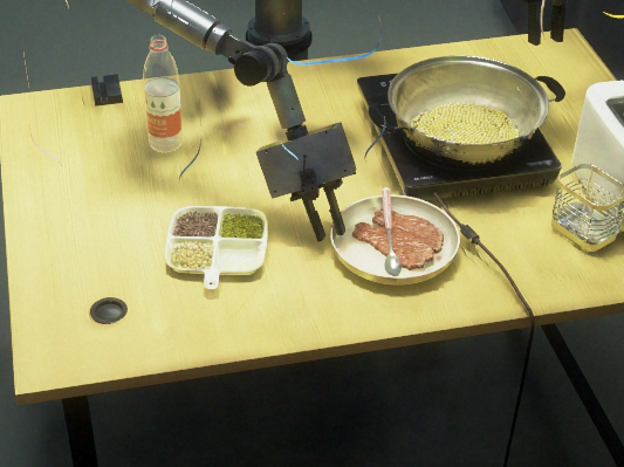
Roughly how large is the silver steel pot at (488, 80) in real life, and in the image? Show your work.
Actual size ≈ 27.3 cm
Edges: (390, 85), (534, 131)
Apparent size = √((534 - 390)² + (131 - 85)²) = 151 px
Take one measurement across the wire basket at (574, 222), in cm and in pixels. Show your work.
Actual size ≈ 13.6 cm
Edges: (580, 247), (596, 167)
Apparent size = √((596 - 580)² + (247 - 167)²) = 82 px
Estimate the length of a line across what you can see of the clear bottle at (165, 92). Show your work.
Actual size ≈ 6.4 cm
Edges: (144, 94), (180, 92)
Apparent size = √((180 - 144)² + (94 - 92)²) = 36 px
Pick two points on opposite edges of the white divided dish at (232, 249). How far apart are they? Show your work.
Actual size ≈ 16.6 cm
Edges: (165, 247), (265, 247)
Apparent size = 265 - 165 = 100 px
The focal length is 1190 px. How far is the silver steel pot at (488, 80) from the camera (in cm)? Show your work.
Distance = focal length × actual size / apparent size = 1190 × 27.3 / 151 = 215.1 cm
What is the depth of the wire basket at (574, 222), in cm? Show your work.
Distance = focal length × actual size / apparent size = 1190 × 13.6 / 82 = 197.4 cm
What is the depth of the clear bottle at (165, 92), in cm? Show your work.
Distance = focal length × actual size / apparent size = 1190 × 6.4 / 36 = 211.6 cm
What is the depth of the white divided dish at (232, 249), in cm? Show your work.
Distance = focal length × actual size / apparent size = 1190 × 16.6 / 100 = 197.5 cm
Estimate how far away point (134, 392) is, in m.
2.74
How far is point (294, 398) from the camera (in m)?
2.72
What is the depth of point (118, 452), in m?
2.60
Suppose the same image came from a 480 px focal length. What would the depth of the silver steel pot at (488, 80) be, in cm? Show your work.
Distance = focal length × actual size / apparent size = 480 × 27.3 / 151 = 86.8 cm
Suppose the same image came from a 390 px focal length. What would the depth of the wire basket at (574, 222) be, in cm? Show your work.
Distance = focal length × actual size / apparent size = 390 × 13.6 / 82 = 64.7 cm
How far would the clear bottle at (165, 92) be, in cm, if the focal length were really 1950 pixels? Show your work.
Distance = focal length × actual size / apparent size = 1950 × 6.4 / 36 = 346.7 cm
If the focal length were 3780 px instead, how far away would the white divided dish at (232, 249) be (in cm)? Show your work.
Distance = focal length × actual size / apparent size = 3780 × 16.6 / 100 = 627.5 cm
